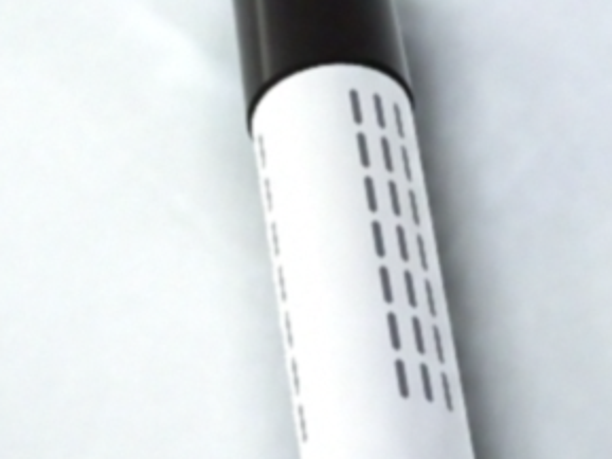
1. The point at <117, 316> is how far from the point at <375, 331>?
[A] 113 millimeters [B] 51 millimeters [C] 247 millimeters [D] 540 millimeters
[B] 51 millimeters
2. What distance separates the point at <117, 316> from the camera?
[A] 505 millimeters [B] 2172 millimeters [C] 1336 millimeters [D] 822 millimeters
[A] 505 millimeters
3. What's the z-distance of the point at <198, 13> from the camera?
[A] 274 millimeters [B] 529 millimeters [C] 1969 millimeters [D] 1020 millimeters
[B] 529 millimeters
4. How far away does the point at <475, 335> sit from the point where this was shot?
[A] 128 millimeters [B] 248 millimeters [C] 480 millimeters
[C] 480 millimeters
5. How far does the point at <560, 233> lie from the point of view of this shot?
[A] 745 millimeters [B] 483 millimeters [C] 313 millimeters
[B] 483 millimeters
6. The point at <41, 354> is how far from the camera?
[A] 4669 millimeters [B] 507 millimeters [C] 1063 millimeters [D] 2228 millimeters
[B] 507 millimeters
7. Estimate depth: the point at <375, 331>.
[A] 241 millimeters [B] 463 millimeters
[B] 463 millimeters
